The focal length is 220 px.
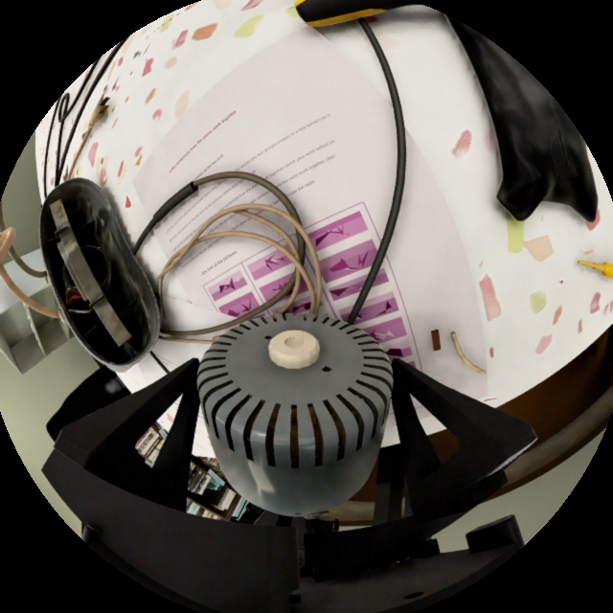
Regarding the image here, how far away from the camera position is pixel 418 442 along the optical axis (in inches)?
3.18

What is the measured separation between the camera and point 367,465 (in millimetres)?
79

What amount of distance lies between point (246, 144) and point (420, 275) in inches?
5.00

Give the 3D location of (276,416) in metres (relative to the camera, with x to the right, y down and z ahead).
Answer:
(-0.013, 0.047, 0.087)

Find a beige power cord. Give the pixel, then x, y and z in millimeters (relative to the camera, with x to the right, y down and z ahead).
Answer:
(315, 256), at (5, -26, 115)

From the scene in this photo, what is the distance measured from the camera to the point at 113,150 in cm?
12.4

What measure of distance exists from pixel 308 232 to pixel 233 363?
0.08m

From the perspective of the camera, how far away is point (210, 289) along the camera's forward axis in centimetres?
15.5

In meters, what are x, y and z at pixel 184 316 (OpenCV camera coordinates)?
(-0.106, 0.009, 0.175)

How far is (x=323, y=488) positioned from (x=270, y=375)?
0.05 meters

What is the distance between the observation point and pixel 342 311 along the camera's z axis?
13.5cm

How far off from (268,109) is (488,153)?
12.7cm

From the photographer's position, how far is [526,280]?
0.09 m

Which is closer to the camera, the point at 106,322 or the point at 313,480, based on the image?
the point at 313,480

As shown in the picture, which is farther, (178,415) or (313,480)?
(178,415)

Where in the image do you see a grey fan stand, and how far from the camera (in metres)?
(96,260), 0.158 metres

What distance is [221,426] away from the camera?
6.3 centimetres

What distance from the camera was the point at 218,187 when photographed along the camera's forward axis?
12.1cm

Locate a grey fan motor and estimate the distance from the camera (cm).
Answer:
[297,351], 8.5 cm

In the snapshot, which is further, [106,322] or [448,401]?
[106,322]
